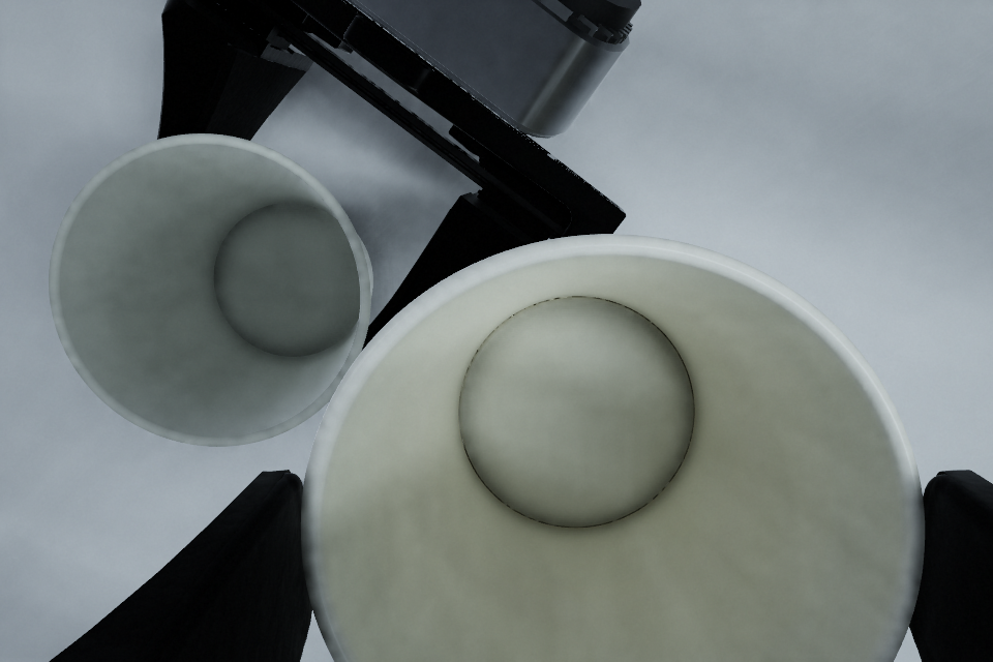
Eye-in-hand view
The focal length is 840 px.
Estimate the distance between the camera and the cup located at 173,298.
10.0 inches
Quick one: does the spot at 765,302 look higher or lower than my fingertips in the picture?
higher
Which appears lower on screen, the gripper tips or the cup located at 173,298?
the gripper tips
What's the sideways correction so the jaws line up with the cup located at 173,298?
left 4.7 inches
